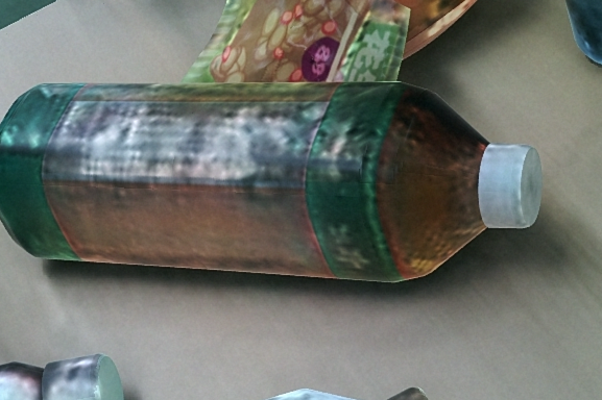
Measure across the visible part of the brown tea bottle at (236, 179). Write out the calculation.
True size ≈ 7.1 cm
Endpoints: (236, 82), (236, 270)
Size in the image = 270 - 82 = 188 px
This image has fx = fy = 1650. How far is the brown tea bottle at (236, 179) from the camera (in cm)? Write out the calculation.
Distance from the camera = focal length · true size / size in the image = 1650 · 7.1 / 188 = 62.3 cm
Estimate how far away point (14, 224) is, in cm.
64.9
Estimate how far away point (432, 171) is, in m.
0.574
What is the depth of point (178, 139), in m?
0.609
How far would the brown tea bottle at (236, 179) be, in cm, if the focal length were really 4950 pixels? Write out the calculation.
Distance from the camera = focal length · true size / size in the image = 4950 · 7.1 / 188 = 186.9 cm
